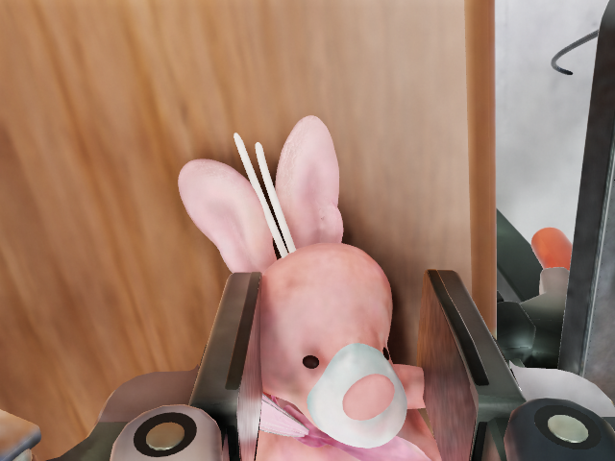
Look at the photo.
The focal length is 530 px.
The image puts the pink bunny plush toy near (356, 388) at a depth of 8.6 cm.
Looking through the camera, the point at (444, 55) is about 9.6 cm away.
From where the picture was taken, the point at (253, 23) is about 9.4 cm away.
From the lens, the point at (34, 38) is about 9.5 cm away.
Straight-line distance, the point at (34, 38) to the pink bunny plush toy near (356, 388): 8.4 cm.
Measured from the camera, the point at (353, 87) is 9.8 cm away.
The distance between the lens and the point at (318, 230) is 10.5 cm.
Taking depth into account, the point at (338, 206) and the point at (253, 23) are 3.8 cm apart.
